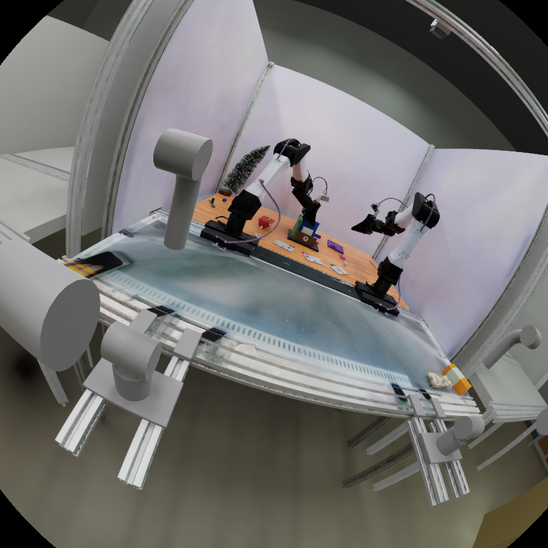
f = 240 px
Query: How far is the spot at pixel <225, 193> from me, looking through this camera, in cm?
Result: roughly 139.5 centimetres
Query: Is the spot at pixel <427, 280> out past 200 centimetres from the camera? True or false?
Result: false
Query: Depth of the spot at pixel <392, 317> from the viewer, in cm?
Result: roughly 84.3 centimetres
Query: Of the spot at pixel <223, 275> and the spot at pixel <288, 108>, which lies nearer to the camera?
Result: the spot at pixel <223, 275>
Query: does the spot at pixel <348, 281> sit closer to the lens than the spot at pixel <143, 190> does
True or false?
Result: false
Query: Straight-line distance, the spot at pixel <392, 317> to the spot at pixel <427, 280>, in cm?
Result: roughly 39.8 centimetres
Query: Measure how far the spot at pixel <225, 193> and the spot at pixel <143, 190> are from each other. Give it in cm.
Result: roughly 76.4 centimetres
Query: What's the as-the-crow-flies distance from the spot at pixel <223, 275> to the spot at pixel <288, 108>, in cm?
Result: roughly 126.1 centimetres
